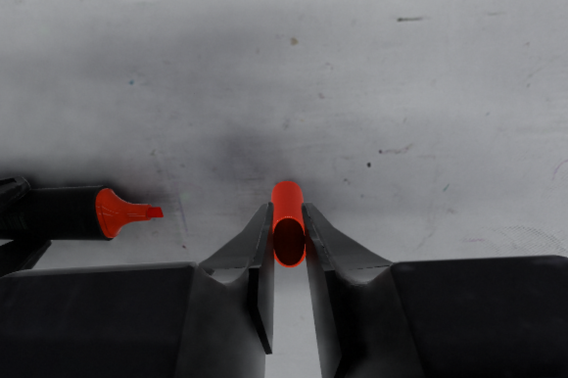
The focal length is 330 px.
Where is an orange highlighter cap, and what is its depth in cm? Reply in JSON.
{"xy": [289, 216], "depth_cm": 13.1}
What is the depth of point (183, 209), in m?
0.172
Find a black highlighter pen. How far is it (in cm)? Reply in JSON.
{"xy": [72, 210], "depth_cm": 15.1}
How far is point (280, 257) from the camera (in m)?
0.139
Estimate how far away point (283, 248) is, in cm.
13.7
